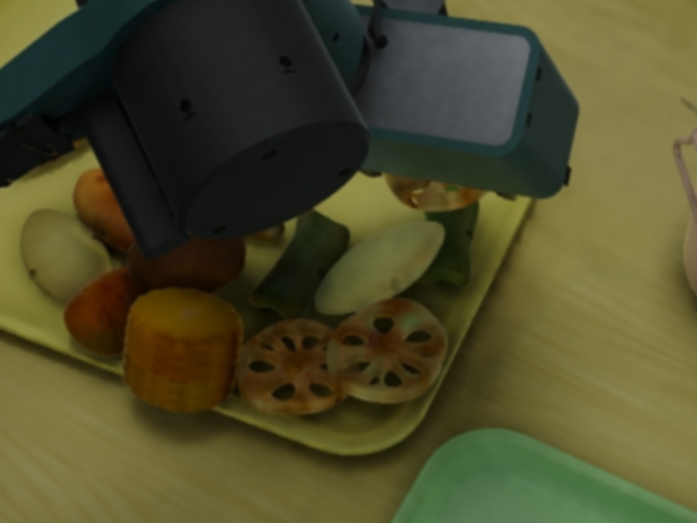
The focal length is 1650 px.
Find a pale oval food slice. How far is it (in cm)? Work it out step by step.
Pixel: (390, 275)
Edge pixels: (316, 308), (443, 227)
Size in the image = √((443 − 316)² + (308 − 227)²) = 151 px
Real size ≈ 6.8 cm
Distance from the camera = focal length × real size / size in the image = 1650 × 6.8 / 151 = 74.3 cm
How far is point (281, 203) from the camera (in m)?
0.430
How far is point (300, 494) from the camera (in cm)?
68.8
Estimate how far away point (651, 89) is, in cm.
82.6
